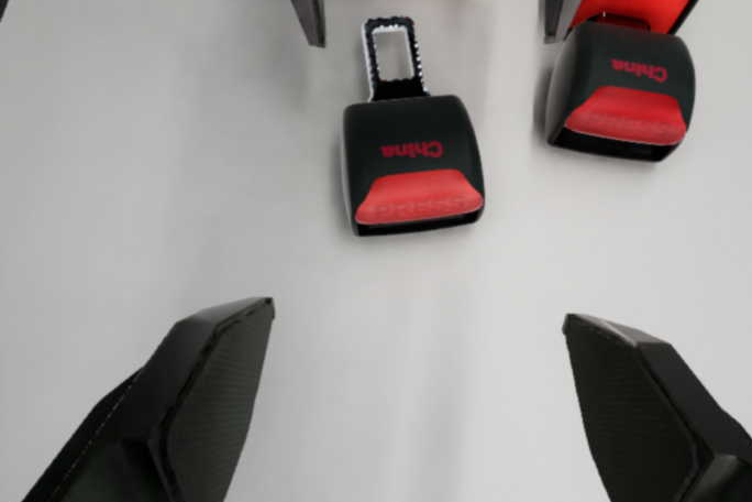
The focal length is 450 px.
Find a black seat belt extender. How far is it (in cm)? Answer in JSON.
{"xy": [393, 141], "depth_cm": 15.5}
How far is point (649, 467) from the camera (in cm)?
7.3
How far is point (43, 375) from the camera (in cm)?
16.3
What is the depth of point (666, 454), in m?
0.068
